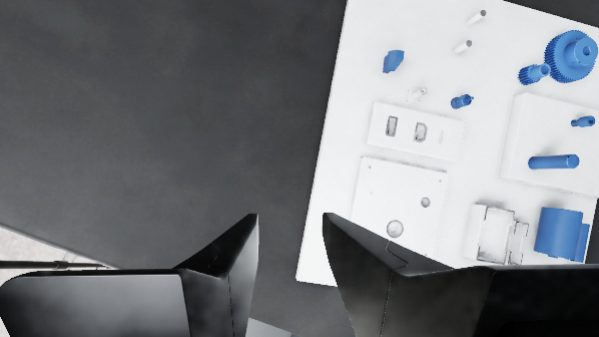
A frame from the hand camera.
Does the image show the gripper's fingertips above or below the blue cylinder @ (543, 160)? below
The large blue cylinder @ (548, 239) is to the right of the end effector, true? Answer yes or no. yes
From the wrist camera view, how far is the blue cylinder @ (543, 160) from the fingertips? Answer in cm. approx. 36.2 cm
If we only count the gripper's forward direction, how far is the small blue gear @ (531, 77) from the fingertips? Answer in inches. approx. 9.1 in
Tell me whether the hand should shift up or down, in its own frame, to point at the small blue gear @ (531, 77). up
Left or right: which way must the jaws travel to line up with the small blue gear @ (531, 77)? right
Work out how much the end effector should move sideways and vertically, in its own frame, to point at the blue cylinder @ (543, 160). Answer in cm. right: 31.1 cm, down: 1.7 cm
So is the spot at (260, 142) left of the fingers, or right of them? left
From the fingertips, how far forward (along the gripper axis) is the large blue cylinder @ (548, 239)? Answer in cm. approx. 16.6 cm
